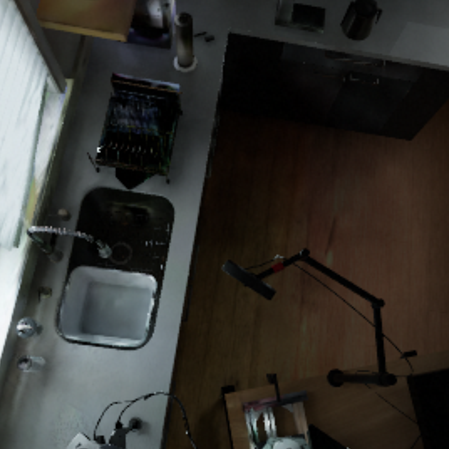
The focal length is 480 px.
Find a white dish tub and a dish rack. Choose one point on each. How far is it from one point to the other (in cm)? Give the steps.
White dish tub: at (118, 292), depth ≈ 219.5 cm
Dish rack: at (153, 134), depth ≈ 205.9 cm
Difference in the image plane ≈ 72.0 cm
Depth difference = 219.5 − 205.9 = 13.6 cm
Distance = √(difference in the image plane² + depth difference²) = √(72.0² + 13.6²) = 73.3 cm
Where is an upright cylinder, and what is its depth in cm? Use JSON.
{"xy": [185, 56], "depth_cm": 219.6}
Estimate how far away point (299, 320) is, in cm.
294.1
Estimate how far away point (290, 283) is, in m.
2.998
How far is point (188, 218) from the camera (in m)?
2.095
